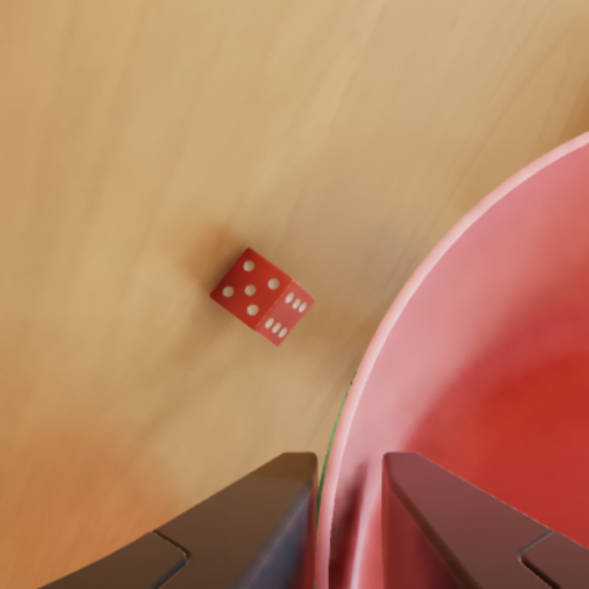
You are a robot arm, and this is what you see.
Operator: As seen in the photo, which lies farther from the camera: point x=392, y=505 or point x=469, y=478? Reply in plain English.
Robot: Point x=469, y=478 is the more distant one.
Operator: As seen in the photo, which lies farther from the camera: point x=379, y=546 or point x=389, y=366? Reply in plain English.
Robot: Point x=379, y=546 is the more distant one.
Operator: As seen in the photo, which lies farther from the camera: point x=165, y=558 or point x=352, y=472? Reply in plain English.
Robot: Point x=352, y=472 is the more distant one.
Operator: how far away is point x=496, y=563 from the camera in this shot
Report lengths in metres. Round it. Reply in plain English.
Robot: 0.08m or so.
Operator: Distance of point x=496, y=563 relative to point x=469, y=478 in metres? Round it. Reply in plain English.
Robot: Somewhere around 0.08m.
